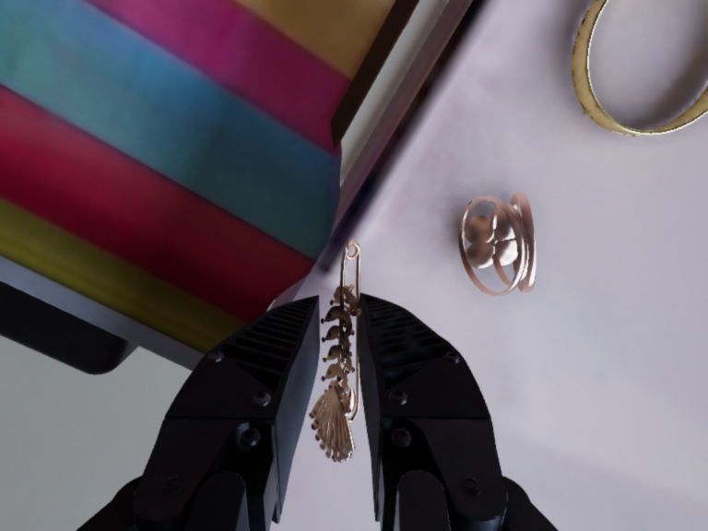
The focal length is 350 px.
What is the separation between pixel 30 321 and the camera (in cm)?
75.7

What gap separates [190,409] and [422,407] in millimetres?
47

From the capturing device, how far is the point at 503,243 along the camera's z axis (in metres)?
0.160

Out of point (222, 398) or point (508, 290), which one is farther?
point (508, 290)

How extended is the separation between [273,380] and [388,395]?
0.093 feet

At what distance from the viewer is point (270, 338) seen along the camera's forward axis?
0.324 ft

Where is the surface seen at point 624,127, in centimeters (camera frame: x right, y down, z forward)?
(11.0, -5.6, 14.3)

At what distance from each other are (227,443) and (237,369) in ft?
0.071

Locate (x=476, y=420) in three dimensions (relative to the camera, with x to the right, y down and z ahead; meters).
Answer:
(0.024, 0.030, 0.069)

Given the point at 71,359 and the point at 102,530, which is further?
the point at 71,359

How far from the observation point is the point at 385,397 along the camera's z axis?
0.074 metres

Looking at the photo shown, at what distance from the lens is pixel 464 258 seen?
0.168 metres

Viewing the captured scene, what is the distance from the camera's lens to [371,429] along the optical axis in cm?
9.0

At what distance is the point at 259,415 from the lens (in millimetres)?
71

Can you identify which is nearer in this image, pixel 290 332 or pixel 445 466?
pixel 445 466

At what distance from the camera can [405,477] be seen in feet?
0.185

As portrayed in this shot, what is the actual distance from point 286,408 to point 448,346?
0.045 meters
